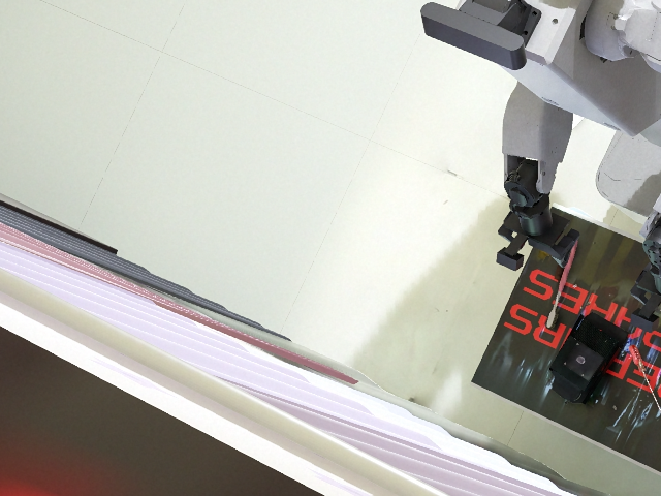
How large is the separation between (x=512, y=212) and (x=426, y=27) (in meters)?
0.817

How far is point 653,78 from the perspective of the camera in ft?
12.253

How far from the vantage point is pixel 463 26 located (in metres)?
3.366

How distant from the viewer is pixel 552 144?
13.129 ft

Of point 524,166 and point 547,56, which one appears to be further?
point 524,166

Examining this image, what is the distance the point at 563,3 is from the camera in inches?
134.35

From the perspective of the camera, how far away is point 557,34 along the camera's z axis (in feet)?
11.183

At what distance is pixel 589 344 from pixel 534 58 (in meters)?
1.154

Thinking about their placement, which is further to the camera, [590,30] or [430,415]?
[430,415]

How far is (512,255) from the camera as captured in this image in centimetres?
408.7

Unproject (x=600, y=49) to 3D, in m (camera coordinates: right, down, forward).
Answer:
(0.407, -0.300, 3.476)

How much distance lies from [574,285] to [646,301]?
46.3cm

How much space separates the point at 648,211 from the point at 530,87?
2.654ft

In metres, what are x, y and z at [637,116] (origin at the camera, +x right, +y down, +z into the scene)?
(0.499, -0.214, 3.742)

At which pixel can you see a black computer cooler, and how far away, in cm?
(597, 332), 445.5 cm

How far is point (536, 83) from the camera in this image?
3.664 metres

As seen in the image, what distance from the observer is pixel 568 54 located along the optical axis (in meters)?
3.447

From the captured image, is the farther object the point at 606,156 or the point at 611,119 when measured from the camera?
the point at 606,156
